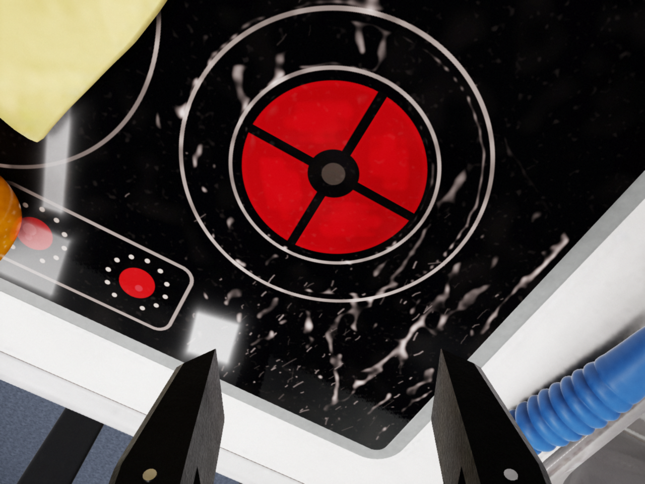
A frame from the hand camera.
### Taking depth into account, what's the distance between the spot at 481,372 and the spot at 570,137? I need it in millimetres. Answer in JSON.
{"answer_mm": 75}

### Say which is nearer to the lens: the spot at 570,137 or the spot at 574,402. Answer in JSON.
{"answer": "spot at 570,137"}

### what is distance between the spot at 166,188 and the spot at 574,402
I need it in millimetres. Answer in JSON.
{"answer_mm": 154}

### checking depth order, the spot at 166,188 or the spot at 376,3 nearer the camera? Answer in JSON.
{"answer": "spot at 376,3"}

### Need to know the nearer one: the spot at 209,34 or the spot at 234,350. Answer in JSON.
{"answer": "spot at 209,34"}

